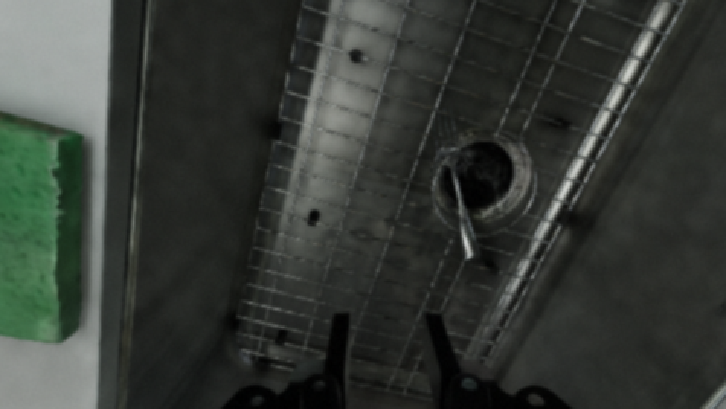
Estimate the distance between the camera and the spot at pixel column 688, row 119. 32.0 centimeters
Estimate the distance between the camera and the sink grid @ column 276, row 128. 38.0 centimeters
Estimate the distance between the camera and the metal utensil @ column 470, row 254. 42.3 centimeters
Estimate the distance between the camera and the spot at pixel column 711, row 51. 31.5 centimeters
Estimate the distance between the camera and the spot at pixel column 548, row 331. 42.0 centimeters
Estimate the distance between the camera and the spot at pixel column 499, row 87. 39.1 centimeters
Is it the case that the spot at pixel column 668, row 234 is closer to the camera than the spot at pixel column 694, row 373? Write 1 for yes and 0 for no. 0
